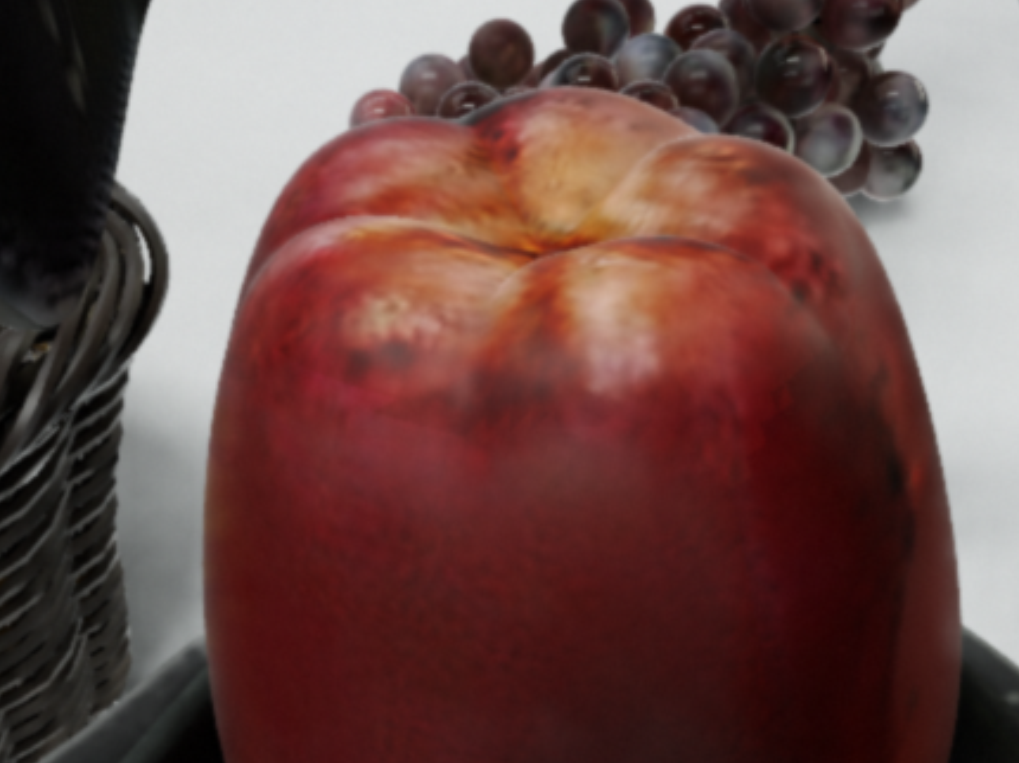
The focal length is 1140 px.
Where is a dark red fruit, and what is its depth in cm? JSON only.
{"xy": [619, 441], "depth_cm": 6.5}
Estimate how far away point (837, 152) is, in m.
0.286
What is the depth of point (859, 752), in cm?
7.9
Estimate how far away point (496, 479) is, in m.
0.067
